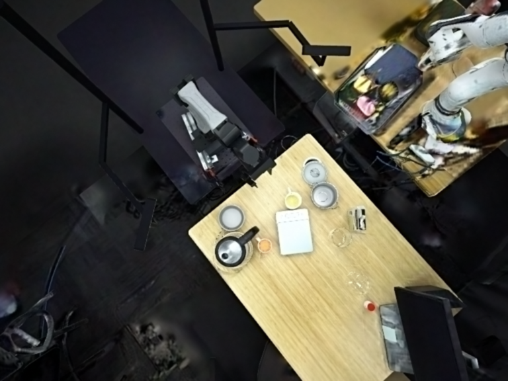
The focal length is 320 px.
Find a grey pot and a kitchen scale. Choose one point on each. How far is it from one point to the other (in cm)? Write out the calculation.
Grey pot: pixel (327, 192), depth: about 149.0 cm
Kitchen scale: pixel (290, 224), depth: about 144.5 cm
Difference across the image: about 23.0 cm
Depth difference = 149.0 - 144.5 = 4.5 cm
Total distance = sqrt(difference across the image^2 + depth difference^2) = sqrt(23.0^2 + 4.5^2) = 23.4 cm
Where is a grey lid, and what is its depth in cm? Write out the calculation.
Pixel: (308, 172)
Edges: (302, 177), (326, 167)
Size in the image = sqrt((326 - 302)^2 + (177 - 167)^2) = 26 px
True size: about 12.0 cm
Distance = focal length * true size / size in the image = 320 * 12.0 / 26 = 147.7 cm
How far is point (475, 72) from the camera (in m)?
1.196
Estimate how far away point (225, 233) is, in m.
1.479
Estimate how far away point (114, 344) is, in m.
2.174
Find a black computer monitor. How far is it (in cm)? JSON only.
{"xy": [423, 316], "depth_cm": 108.4}
